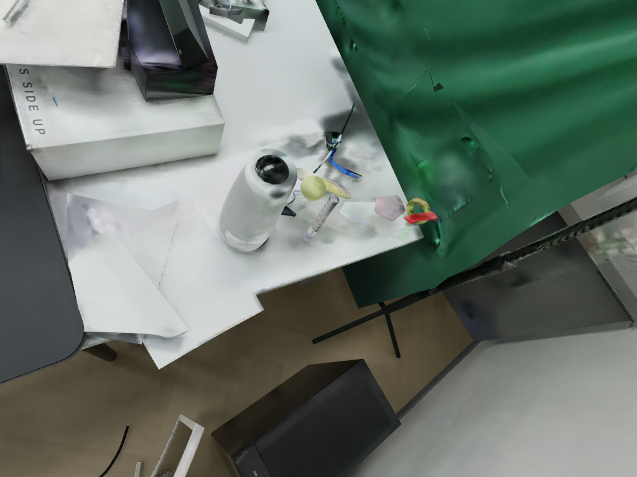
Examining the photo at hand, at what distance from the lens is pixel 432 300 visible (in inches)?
70.30

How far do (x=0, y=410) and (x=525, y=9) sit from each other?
164.7cm

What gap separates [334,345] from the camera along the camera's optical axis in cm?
153.9

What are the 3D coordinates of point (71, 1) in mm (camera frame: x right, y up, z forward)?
(-392, 377, 606)

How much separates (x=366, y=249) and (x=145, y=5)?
0.653m

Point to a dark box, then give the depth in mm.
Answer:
(150, 43), 663 mm

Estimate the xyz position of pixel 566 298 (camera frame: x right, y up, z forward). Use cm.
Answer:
(86.8, -21.0, 133.6)

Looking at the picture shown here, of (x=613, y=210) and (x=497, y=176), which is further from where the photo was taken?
(x=497, y=176)

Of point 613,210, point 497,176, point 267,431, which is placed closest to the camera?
point 613,210

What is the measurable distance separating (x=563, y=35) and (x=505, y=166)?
255 mm

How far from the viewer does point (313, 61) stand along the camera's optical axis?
1046 mm

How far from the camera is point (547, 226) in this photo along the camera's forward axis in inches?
50.39

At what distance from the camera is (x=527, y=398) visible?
1131mm

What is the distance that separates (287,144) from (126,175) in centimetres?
36.3

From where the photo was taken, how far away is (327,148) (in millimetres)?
961

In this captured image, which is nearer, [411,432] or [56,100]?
[56,100]

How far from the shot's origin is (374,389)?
1045mm

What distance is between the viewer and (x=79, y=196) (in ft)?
2.319
